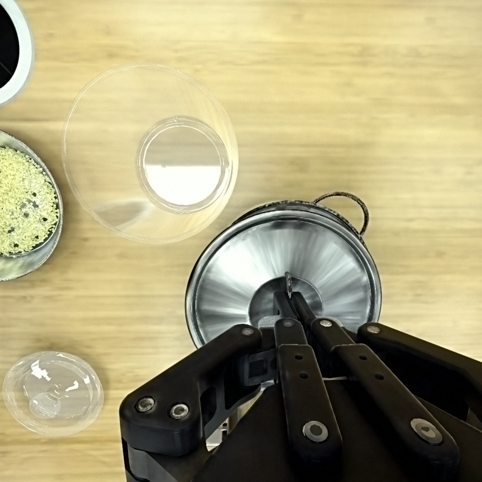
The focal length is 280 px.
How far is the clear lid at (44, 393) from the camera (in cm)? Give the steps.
Physical span: about 9.1 cm
Opposite edges: (2, 393), (103, 393)
Span in pixels = 103 - 2 = 101 px
Depth = focal length * physical span / span in pixels = 280 * 9.1 / 101 = 25.2 cm
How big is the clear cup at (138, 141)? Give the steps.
Physical span: about 8.6 cm
Opposite edges: (84, 87), (215, 218)
Span in pixels = sqrt((215 - 84)^2 + (218 - 87)^2) = 185 px
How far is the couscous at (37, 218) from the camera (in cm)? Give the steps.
Physical span: about 3.4 cm
Opposite edges: (33, 235), (44, 198)
Span in pixels = sqrt((44 - 33)^2 + (235 - 198)^2) = 39 px
Depth = focal length * physical span / span in pixels = 280 * 3.4 / 39 = 24.4 cm
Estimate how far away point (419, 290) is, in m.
0.268
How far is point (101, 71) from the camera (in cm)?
22.1
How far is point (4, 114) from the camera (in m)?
0.226
